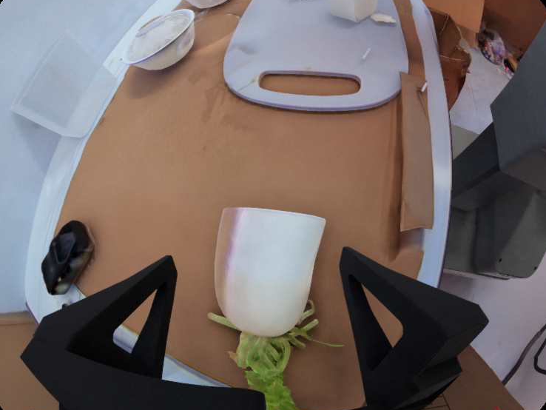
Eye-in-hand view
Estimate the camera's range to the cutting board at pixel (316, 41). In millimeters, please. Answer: 209 mm
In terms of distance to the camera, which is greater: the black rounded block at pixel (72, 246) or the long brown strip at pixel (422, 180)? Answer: The black rounded block
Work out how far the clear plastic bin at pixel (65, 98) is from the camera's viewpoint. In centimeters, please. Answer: 21.3 cm
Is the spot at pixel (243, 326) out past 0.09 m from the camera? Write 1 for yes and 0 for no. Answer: 1
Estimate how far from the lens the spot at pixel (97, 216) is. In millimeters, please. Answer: 223 mm
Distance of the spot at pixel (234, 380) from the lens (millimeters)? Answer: 147 mm
